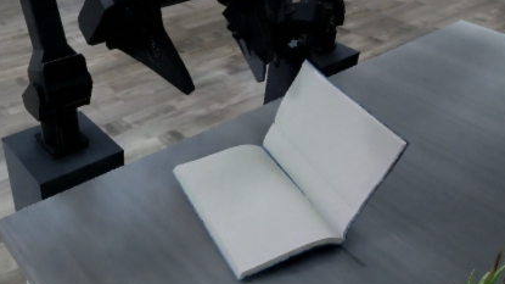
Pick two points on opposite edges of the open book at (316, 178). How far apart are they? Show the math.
Actual size ≈ 25.1 cm
Opposite edges: (222, 256), (384, 123)
Size in pixels = √((384 - 222)² + (256 - 123)²) = 210 px
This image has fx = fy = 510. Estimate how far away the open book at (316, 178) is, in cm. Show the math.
Depth = focal length · actual size / size in pixels = 510 · 25.1 / 210 = 61.0 cm
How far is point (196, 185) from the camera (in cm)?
71.2
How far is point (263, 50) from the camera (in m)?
0.448
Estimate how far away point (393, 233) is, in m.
0.663
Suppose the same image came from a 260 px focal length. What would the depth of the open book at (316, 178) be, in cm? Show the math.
Depth = focal length · actual size / size in pixels = 260 · 25.1 / 210 = 31.1 cm
